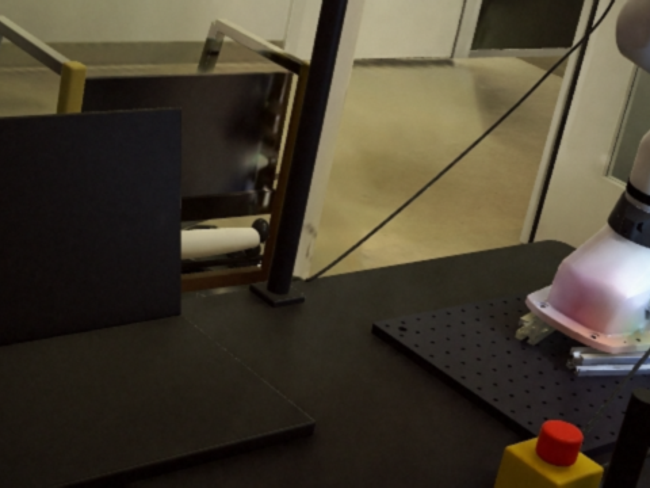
1. Roughly how far is point (642, 419) from point (222, 354) in the actual scene?
[a] 47 centimetres
[b] 27 centimetres
[c] 15 centimetres
[a] 47 centimetres
2. Identify whichever of point (642, 419) and point (341, 278) lies farther from the camera.
[a] point (642, 419)
[b] point (341, 278)
[b] point (341, 278)
3. Between point (10, 129) and point (443, 324), which is at greater depth?
[a] point (10, 129)
[b] point (443, 324)
[b] point (443, 324)
4. Is the camera more than 300 centimetres away from point (222, 354)?
[a] No
[b] Yes
[a] No
5. Distance from point (341, 278) to point (10, 129)?
[a] 53 centimetres
[b] 29 centimetres
[a] 53 centimetres
6. which is nearer, point (638, 256) or point (197, 263)
[a] point (638, 256)
[b] point (197, 263)
[a] point (638, 256)
